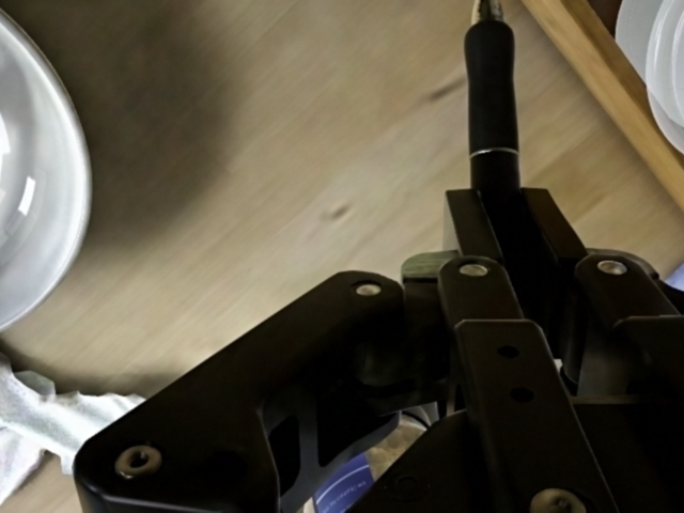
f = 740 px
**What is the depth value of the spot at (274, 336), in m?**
Looks like 0.106 metres.

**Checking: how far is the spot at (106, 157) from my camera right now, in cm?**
The camera is 30.4 centimetres from the spot at (106, 157).

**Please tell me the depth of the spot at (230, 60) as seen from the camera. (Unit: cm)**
29.4 centimetres or so.

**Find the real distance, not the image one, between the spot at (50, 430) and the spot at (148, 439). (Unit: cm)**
Somewhere around 27.7 centimetres.

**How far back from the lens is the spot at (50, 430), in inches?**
Its depth is about 13.2 inches.

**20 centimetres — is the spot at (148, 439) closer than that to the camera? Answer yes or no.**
Yes

